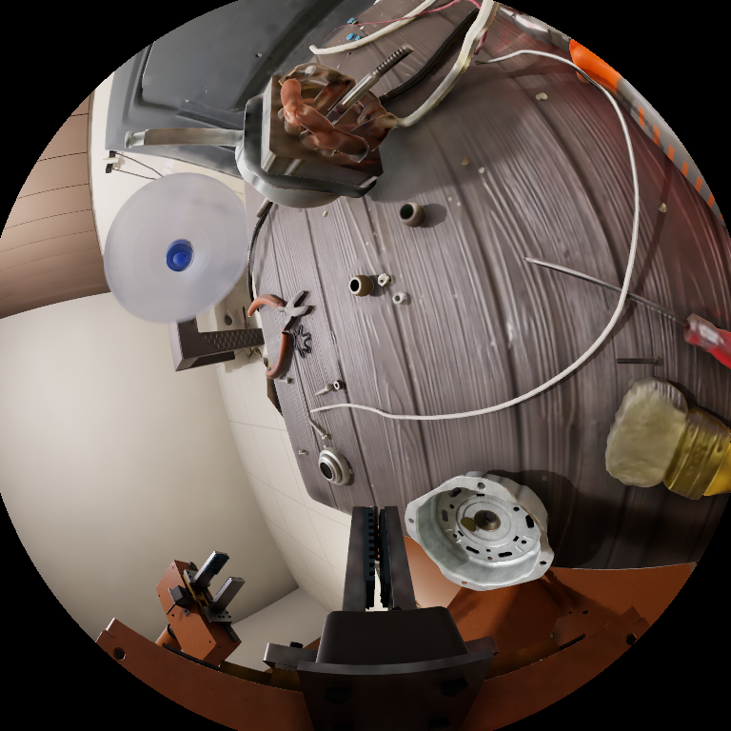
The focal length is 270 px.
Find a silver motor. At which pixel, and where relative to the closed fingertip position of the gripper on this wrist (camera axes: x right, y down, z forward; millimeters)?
(311, 165), offset (-33, -182, 0)

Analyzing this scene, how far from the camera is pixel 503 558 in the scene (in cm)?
13.2

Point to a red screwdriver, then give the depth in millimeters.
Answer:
(640, 299), 69 millimeters

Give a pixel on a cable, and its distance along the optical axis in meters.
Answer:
(418, 79), 0.104 meters

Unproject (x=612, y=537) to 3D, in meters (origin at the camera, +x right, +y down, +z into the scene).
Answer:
(0.148, 0.103, 0.085)

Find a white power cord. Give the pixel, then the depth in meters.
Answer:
(442, 91), 0.095 meters

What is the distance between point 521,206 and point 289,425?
311 mm

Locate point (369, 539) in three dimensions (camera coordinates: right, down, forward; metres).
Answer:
(0.002, 0.068, 0.090)

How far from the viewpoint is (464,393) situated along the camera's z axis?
0.149 metres

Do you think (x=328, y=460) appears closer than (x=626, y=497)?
No

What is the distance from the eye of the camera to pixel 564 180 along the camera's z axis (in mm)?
82

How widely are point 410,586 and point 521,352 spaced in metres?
0.117

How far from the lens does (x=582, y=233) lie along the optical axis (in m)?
0.085

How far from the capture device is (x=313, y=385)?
255 mm

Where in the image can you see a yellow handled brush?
[649,448]

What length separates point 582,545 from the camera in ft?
0.327

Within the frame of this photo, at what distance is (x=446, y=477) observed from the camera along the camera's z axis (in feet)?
0.549

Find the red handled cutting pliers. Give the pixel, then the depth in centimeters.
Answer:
(295,309), 24.0 centimeters

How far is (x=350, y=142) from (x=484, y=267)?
9.7 cm

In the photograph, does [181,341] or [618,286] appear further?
[181,341]

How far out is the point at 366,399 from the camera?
0.207 metres

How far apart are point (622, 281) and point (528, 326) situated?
0.184 feet

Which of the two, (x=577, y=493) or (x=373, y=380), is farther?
(x=373, y=380)
